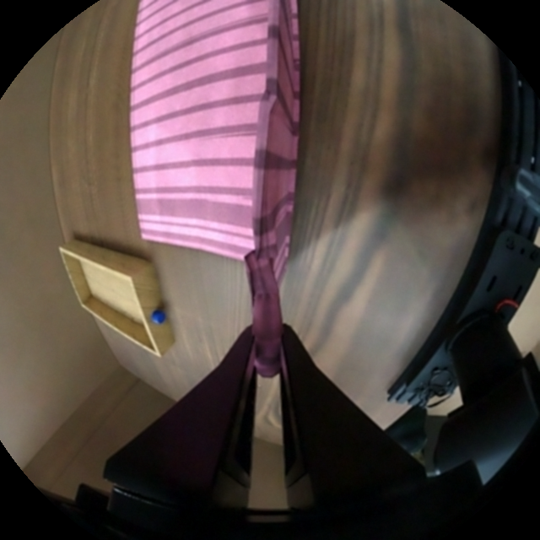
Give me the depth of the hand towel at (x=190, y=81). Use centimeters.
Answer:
14.3 centimeters
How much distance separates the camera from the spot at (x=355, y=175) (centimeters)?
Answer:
14.9 centimeters
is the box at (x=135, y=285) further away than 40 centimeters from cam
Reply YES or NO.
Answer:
NO
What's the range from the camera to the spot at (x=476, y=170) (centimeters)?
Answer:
10.6 centimeters
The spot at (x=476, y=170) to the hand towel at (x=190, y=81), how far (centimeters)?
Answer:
26.0 centimeters
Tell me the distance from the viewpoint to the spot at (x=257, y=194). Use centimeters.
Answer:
7.7 centimeters
